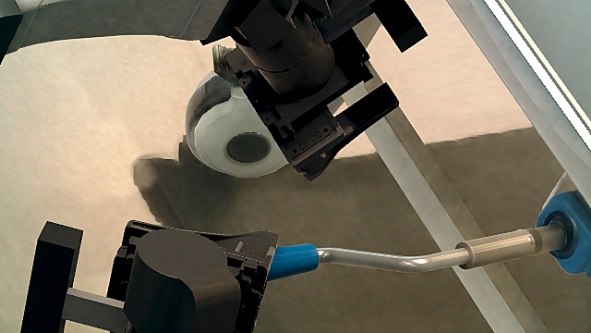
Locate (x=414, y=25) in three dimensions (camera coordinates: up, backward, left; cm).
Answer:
(10.9, -162.5, -9.2)

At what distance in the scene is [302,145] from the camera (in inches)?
65.85

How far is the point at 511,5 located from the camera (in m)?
1.468

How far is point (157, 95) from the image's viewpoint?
2079 mm

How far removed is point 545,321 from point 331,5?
0.623 meters

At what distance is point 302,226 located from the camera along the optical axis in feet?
6.695

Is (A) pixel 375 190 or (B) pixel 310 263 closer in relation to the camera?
(B) pixel 310 263

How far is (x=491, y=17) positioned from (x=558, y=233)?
0.163 meters

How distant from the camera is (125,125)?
2033 mm

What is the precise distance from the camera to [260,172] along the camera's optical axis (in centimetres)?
201.9

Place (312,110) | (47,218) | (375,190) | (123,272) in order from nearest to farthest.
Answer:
(123,272)
(312,110)
(47,218)
(375,190)

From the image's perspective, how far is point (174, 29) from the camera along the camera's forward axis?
4.915ft

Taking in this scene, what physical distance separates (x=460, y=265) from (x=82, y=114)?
0.647 metres

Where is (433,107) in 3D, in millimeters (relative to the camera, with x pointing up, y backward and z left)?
(63, -2244, -148)

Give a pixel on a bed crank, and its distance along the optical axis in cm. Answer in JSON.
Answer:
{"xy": [538, 237], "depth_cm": 149.8}

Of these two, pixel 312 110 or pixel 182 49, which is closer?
pixel 312 110

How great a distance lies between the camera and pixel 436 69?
90.11 inches

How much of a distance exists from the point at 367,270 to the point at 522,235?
0.556m
